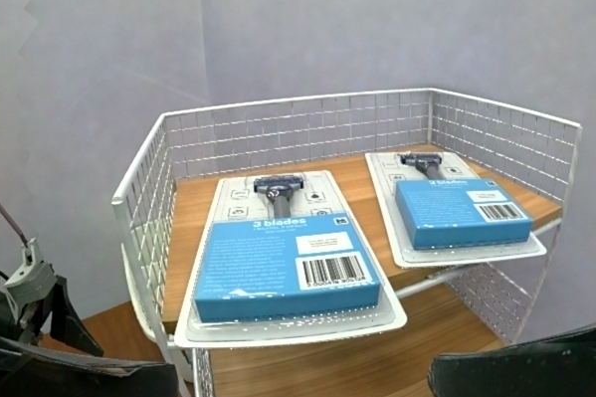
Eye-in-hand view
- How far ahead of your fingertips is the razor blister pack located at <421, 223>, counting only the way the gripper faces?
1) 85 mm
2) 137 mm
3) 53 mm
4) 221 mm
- 1
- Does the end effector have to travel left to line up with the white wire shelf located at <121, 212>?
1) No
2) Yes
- 2
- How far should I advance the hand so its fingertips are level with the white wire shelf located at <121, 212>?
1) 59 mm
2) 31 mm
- 2
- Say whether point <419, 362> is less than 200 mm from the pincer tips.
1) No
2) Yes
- 1
